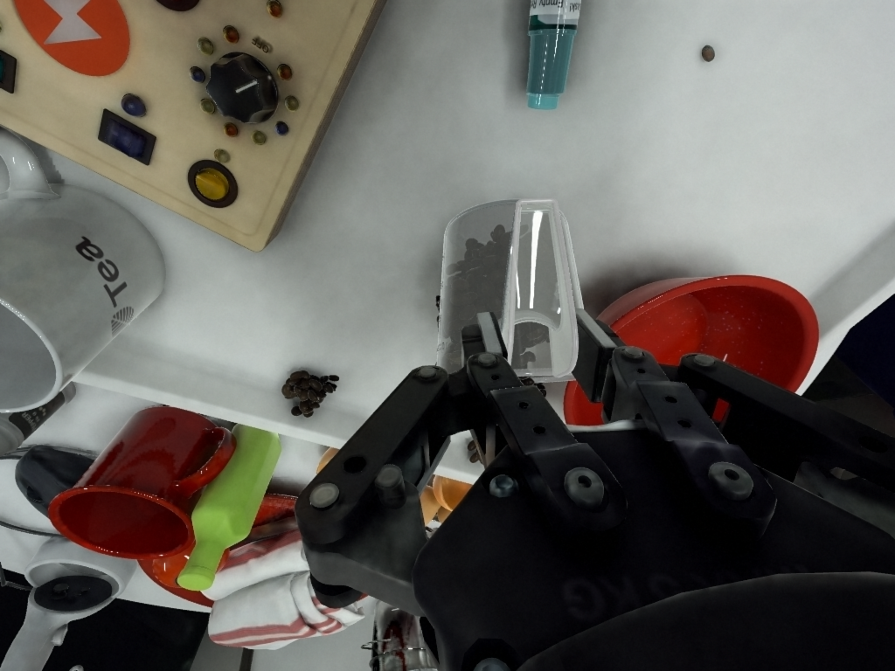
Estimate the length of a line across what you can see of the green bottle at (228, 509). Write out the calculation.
Physical size ≈ 4.2 cm
Endpoints: (200, 498), (254, 520)
Size in pixels = sqrt((254 - 200)^2 + (520 - 498)^2) = 58 px
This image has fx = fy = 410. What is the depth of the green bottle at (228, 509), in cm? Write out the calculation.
Depth = focal length * physical size / size in pixels = 410 * 4.2 / 58 = 29.7 cm
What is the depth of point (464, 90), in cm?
21.4
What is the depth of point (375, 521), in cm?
8.2
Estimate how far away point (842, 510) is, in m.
0.075
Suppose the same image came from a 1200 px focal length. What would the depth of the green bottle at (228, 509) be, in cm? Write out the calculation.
Depth = focal length * physical size / size in pixels = 1200 * 4.2 / 58 = 86.9 cm
